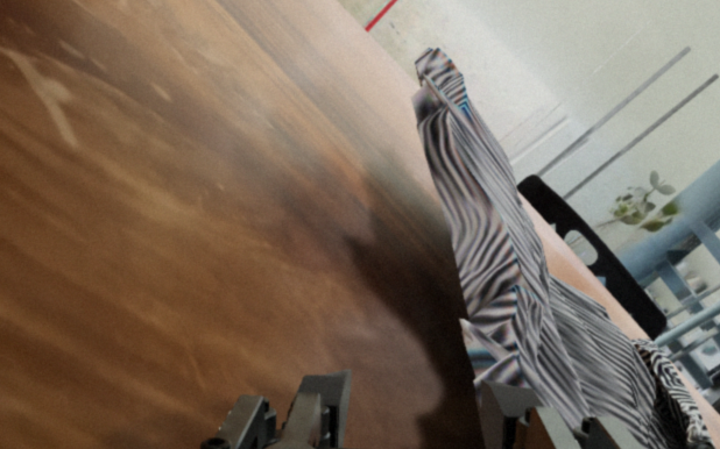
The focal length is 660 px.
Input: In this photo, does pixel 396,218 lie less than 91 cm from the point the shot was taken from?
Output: yep
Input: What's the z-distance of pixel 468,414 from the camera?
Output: 37.0 cm
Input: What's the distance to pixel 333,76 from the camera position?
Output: 59.8 cm
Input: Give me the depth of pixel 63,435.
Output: 17.3 cm
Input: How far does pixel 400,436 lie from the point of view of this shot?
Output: 30.0 cm
